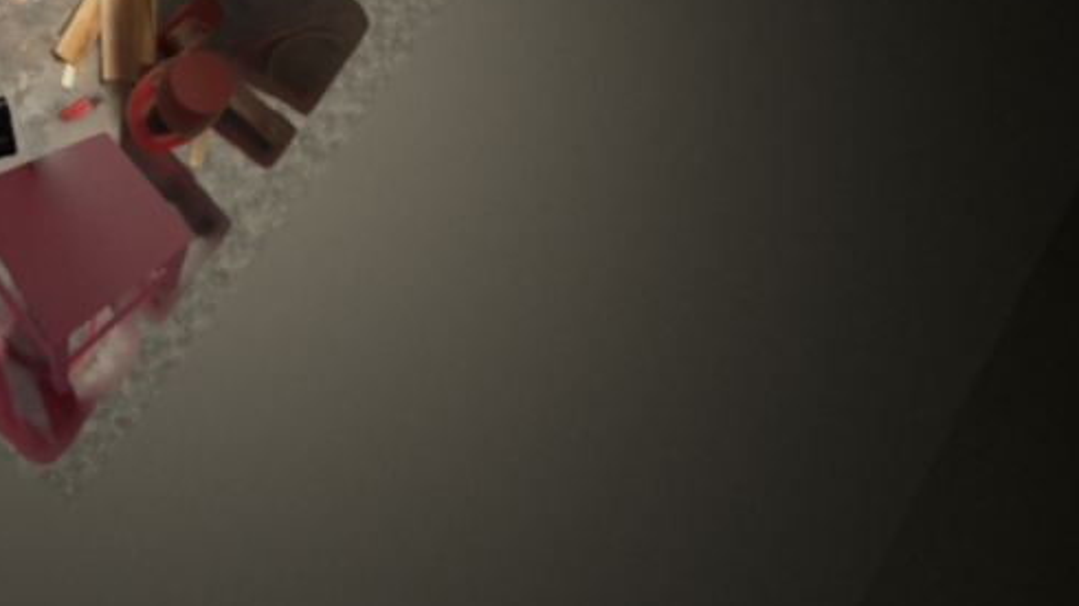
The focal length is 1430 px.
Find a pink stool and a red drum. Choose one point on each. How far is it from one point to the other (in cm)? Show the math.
Pink stool: pixel (29, 211), depth ≈ 273.2 cm
Red drum: pixel (174, 99), depth ≈ 288.8 cm
Difference across the image ≈ 34.7 cm
Depth difference = 288.8 − 273.2 = 15.6 cm
Distance = √(difference across the image² + depth difference²) = √(34.7² + 15.6²) = 38.0 cm
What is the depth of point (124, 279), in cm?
279.4
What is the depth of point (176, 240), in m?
2.844
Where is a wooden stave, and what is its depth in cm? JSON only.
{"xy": [148, 47], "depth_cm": 316.5}
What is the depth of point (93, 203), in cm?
278.3
